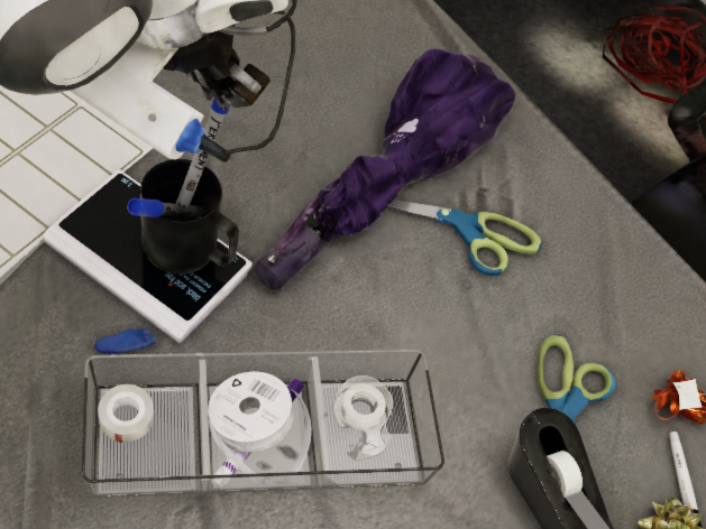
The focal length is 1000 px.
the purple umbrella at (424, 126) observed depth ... 1.176 m
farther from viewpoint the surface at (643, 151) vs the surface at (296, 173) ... the surface at (643, 151)
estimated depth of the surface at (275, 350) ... 1.049 m
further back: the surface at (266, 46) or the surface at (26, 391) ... the surface at (266, 46)
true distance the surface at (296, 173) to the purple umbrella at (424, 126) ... 0.160 m
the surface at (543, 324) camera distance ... 1.128 m
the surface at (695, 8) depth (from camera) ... 2.533 m
